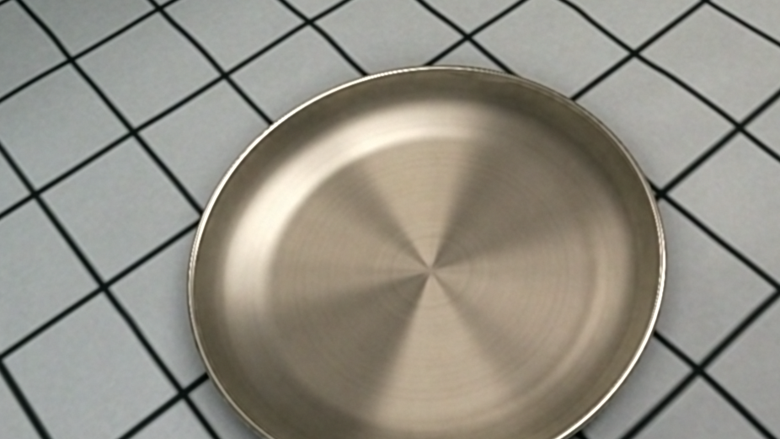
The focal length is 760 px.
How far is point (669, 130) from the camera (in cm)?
25.0
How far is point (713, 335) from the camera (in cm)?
21.7
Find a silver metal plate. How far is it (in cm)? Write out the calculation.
Position in the image: (323, 265)
Opposite edges: (198, 352), (656, 199)
Size in pixels = √((656 − 198)² + (352 − 199)²) = 483 px
Physical size ≈ 13.7 cm
Depth = focal length × physical size / size in pixels = 760 × 13.7 / 483 = 21.6 cm
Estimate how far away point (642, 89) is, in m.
0.259
